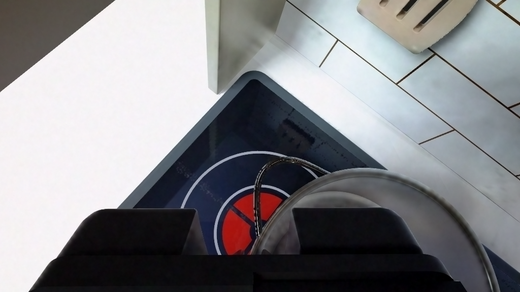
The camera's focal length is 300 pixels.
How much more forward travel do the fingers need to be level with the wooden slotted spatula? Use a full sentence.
Moving straight along its axis, the tool tip reaches the level of the wooden slotted spatula after 4.2 centimeters.
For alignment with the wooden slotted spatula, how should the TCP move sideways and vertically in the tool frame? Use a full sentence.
Before approaching the wooden slotted spatula, the arm must first move 6.6 centimeters right and 11.2 centimeters up.
